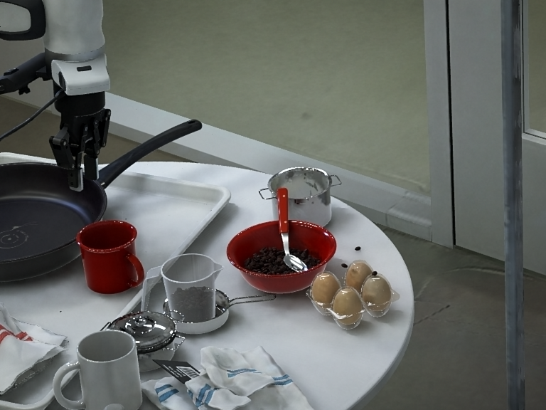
Guess how far the white mug at x=99, y=369 is from the lens.
approx. 2.96 m

Guess how far the red cup at x=103, y=260 is from the lens.
approx. 3.24 m

Guess how far the red-handled spoon at x=283, y=196 is from the lens.
approx. 3.35 m

Guess how far the red bowl at x=237, y=250 is from the lens.
approx. 3.29 m

Guess how far the clear plastic cup at x=183, y=297 is from the lens.
approx. 3.15 m

